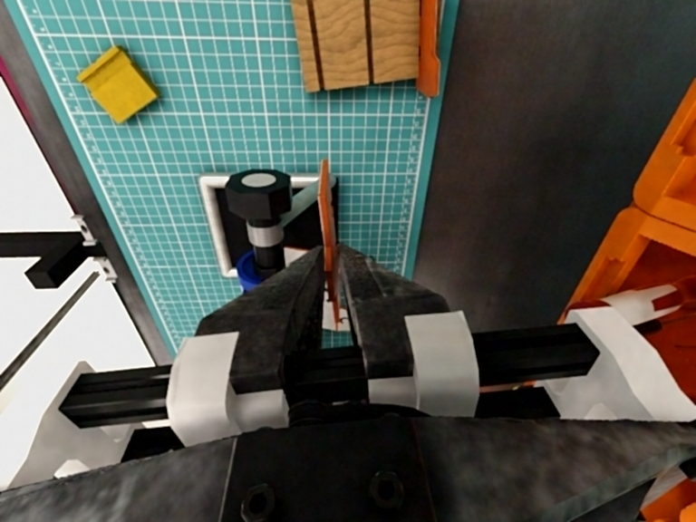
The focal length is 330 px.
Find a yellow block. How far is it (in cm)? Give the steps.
Pixel: (113, 81)
Edges: (98, 102), (140, 67)
Size in the image = √((140 − 98)² + (102 − 67)²) = 55 px
Physical size ≈ 4.1 cm
Distance from the camera = focal length × physical size / size in the image = 330 × 4.1 / 55 = 24.6 cm
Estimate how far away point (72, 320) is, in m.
1.37
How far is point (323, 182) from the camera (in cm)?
13.8
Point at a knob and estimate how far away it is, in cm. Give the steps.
Pixel: (248, 189)
Edges: (226, 198), (292, 198)
Size in the image = 292 − 226 = 66 px
Physical size ≈ 3.9 cm
Distance from the camera = focal length × physical size / size in the image = 330 × 3.9 / 66 = 19.5 cm
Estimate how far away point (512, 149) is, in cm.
29.5
